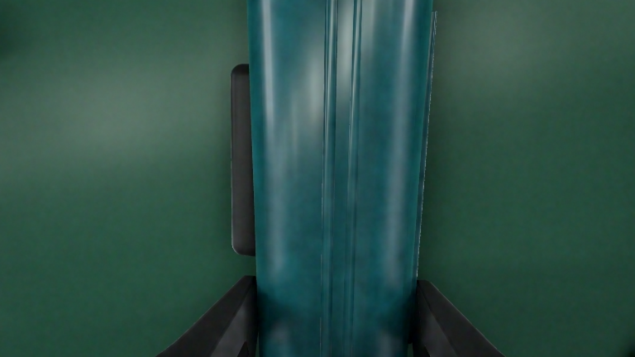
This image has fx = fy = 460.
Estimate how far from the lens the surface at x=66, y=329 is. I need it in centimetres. 13
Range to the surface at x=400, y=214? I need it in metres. 0.09
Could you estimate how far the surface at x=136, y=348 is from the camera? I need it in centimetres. 13
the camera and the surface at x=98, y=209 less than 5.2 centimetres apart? no
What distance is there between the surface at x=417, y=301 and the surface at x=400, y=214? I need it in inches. 1
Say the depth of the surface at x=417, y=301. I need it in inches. 4
